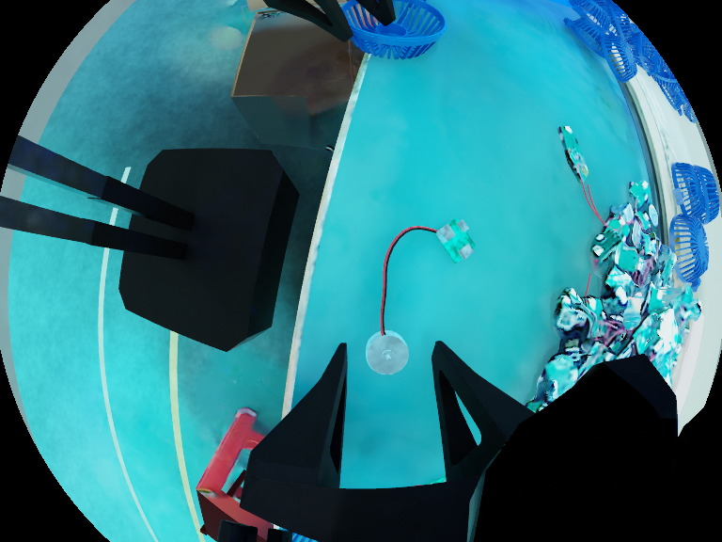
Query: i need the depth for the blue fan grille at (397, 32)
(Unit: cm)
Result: 15.5 centimetres
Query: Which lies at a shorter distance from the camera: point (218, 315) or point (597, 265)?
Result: point (597, 265)
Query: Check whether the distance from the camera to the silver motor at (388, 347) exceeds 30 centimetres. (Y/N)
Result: N
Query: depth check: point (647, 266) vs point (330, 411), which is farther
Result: point (647, 266)
